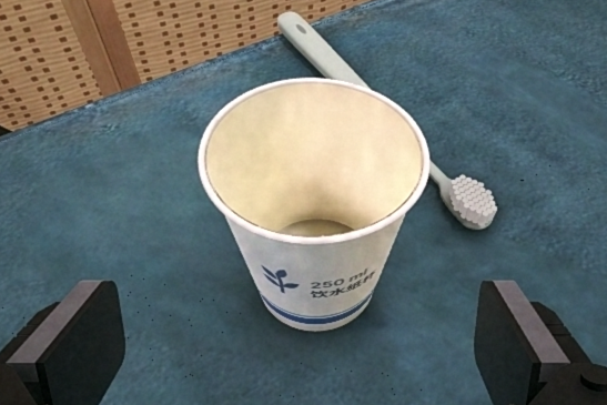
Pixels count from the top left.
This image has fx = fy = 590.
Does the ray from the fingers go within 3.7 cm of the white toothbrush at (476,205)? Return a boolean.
false
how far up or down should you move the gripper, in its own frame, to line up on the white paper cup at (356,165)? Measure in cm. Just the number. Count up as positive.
0.8
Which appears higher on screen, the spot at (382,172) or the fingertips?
the spot at (382,172)
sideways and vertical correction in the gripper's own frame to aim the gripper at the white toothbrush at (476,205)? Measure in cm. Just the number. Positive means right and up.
(7.5, -1.6)
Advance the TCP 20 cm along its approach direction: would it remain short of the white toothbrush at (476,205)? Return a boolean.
false
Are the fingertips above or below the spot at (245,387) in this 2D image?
above
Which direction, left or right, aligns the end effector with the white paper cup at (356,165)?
right
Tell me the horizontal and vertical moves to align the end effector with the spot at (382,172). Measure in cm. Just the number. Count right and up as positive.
(2.8, 0.8)
